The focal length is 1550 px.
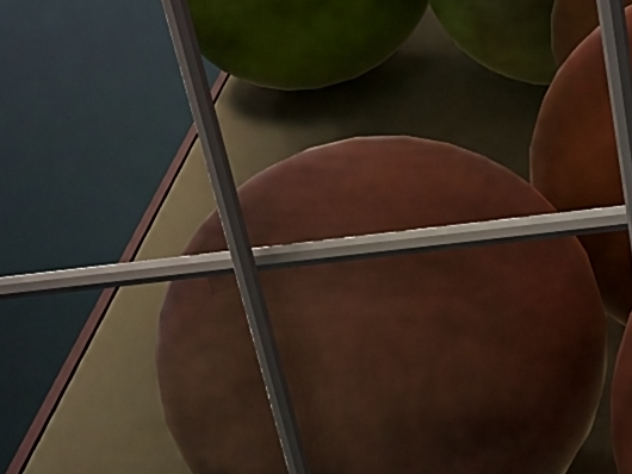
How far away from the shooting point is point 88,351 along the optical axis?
36.4 cm

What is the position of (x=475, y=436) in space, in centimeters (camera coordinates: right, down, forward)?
(2.4, 3.0, 23.4)

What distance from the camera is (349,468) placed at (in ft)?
0.767

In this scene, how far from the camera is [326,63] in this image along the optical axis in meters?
0.448

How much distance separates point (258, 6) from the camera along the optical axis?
1.426 ft

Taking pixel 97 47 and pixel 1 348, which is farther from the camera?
pixel 97 47

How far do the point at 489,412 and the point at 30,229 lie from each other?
134.1 cm

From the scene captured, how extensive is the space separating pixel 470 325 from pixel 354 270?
0.019 meters

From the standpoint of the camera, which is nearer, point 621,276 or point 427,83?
point 621,276

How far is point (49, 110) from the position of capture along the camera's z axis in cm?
183.5

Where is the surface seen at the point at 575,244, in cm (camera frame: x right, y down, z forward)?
(4.3, 0.1, 25.7)

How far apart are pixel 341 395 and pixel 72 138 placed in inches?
60.45

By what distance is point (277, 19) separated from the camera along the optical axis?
1.429 feet

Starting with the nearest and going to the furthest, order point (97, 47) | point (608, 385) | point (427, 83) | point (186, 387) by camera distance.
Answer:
1. point (186, 387)
2. point (608, 385)
3. point (427, 83)
4. point (97, 47)

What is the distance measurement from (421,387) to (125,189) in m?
1.362

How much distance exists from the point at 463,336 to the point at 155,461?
106 mm

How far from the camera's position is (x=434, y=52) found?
1.607 feet

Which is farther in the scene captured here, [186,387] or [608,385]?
[608,385]

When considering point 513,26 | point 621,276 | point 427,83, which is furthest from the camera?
point 427,83

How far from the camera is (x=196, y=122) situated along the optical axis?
19.1cm

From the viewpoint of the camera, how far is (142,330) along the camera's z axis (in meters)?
0.368

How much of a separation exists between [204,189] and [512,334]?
0.209m

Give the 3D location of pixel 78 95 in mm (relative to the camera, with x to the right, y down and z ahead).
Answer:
(-284, -169, 1859)
